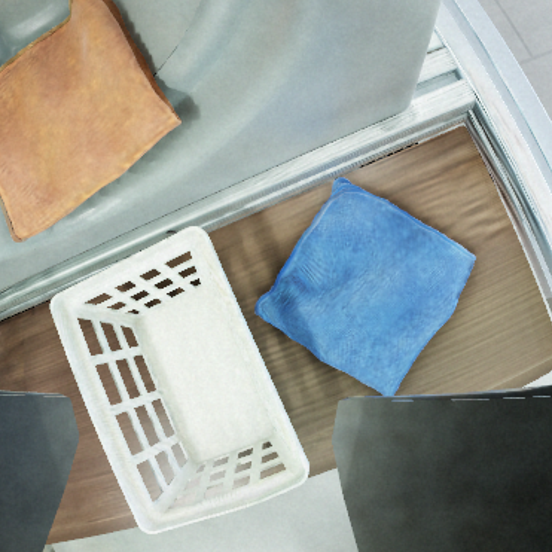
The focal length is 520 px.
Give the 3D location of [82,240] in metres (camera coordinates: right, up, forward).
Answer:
(-0.108, 0.019, 0.279)

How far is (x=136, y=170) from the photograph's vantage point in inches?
9.78

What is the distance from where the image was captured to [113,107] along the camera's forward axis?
217mm

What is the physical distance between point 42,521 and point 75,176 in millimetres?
179

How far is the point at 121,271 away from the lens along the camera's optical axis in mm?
279

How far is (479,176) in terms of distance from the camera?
1.034 ft

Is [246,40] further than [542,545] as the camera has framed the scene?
Yes

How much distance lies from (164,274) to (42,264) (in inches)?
2.98

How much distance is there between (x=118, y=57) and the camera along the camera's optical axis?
8.03 inches

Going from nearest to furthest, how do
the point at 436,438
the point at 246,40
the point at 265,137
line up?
the point at 436,438 < the point at 246,40 < the point at 265,137

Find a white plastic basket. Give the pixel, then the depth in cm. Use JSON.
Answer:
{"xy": [206, 348], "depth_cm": 32.6}

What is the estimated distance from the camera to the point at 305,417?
318 mm

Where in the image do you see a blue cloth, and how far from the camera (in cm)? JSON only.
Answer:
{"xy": [366, 284], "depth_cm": 31.1}

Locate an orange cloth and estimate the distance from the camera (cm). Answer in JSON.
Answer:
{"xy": [87, 64], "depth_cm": 21.9}

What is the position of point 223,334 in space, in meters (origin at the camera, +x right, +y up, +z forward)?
(-0.032, -0.036, 0.326)

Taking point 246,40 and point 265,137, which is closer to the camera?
point 246,40

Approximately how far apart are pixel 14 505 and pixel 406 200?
11.56 inches

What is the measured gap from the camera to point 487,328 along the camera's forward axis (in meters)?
0.31

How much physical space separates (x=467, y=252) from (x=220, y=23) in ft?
0.66

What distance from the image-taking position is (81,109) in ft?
0.73
